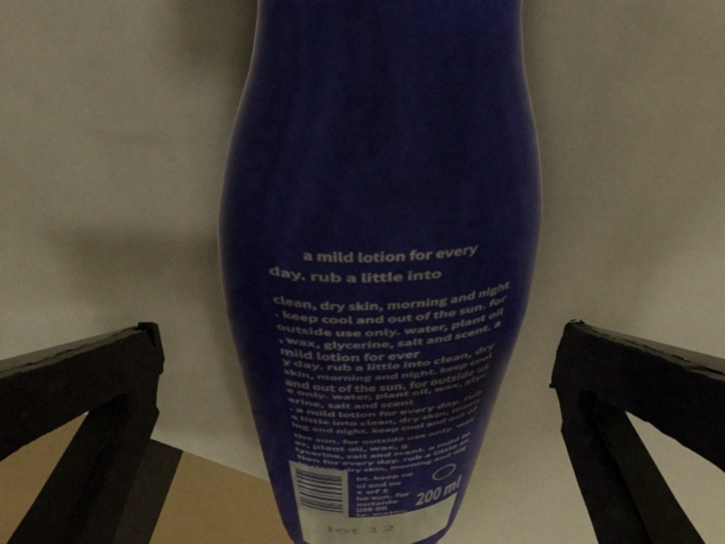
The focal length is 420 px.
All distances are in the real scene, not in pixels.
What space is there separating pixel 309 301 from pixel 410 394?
0.025 m

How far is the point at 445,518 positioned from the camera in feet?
0.347

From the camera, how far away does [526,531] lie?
6.84 inches

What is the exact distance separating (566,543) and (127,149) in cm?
21.7

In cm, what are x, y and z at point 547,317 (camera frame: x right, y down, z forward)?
(4.5, 1.1, 10.3)

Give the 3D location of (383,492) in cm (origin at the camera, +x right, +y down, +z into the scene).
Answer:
(0.4, 4.6, 8.8)

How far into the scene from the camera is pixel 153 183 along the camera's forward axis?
8.3 cm

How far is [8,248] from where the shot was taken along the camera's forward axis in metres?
0.092

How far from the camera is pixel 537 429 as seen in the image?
5.16 inches

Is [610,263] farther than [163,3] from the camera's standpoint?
Yes

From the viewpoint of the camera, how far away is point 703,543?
0.059 m

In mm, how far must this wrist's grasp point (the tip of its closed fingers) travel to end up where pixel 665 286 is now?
73

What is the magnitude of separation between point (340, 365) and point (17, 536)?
0.051 meters

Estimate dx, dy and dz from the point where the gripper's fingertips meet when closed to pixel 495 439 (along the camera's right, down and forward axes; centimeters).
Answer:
(4.3, 3.8, 5.1)

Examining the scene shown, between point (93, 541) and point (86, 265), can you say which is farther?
point (86, 265)

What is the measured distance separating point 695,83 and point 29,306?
5.74 inches

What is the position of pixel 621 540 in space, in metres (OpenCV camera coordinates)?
(0.038, 0.039, 0.062)

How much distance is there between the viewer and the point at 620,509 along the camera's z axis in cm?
6.3

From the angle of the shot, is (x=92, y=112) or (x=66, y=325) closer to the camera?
(x=92, y=112)

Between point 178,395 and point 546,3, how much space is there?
4.95 inches

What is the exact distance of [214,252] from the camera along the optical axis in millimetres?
92

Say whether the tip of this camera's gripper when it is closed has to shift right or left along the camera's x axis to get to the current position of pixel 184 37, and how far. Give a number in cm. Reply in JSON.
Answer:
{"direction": "left", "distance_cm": 2.7}

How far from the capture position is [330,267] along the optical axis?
0.178 feet

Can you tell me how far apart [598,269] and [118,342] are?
0.319 feet

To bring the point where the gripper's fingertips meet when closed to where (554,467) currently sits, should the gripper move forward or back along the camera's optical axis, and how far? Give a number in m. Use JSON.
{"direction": "forward", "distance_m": 0.061}

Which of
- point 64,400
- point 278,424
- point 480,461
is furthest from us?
point 480,461

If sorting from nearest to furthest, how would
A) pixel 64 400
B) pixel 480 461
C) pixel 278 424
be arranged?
pixel 64 400 → pixel 278 424 → pixel 480 461
